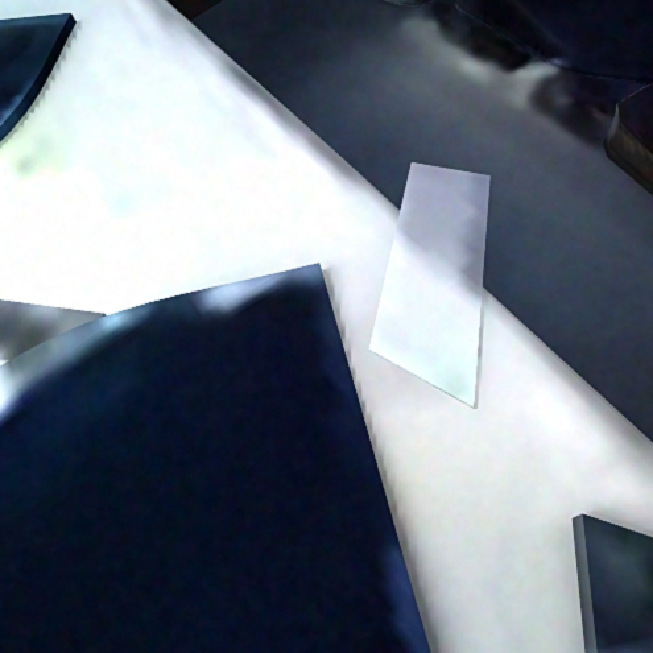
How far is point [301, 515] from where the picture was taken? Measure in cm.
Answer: Approx. 11.4 centimeters.
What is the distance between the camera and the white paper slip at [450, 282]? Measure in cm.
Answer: Approx. 13.9 centimeters.
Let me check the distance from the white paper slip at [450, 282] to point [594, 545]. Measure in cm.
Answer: Approx. 6.7 centimeters.
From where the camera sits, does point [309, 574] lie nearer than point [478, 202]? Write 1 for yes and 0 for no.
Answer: 1
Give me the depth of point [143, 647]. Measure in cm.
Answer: Approx. 10.6 centimeters.
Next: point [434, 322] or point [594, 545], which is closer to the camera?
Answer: Point [594, 545].
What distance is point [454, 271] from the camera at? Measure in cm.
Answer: Approx. 14.0 centimeters.
